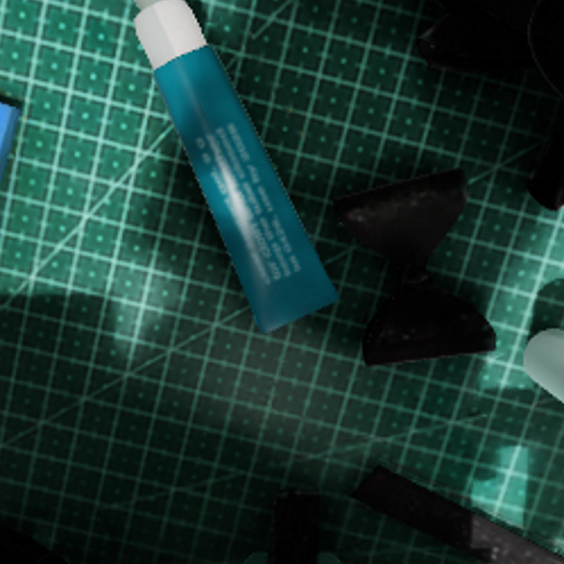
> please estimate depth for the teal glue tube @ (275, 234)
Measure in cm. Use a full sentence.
The camera is separated from the teal glue tube @ (275, 234) by 12.4 cm.
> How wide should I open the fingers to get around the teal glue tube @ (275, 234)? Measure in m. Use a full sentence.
The teal glue tube @ (275, 234) is roughly 0.019 m across.
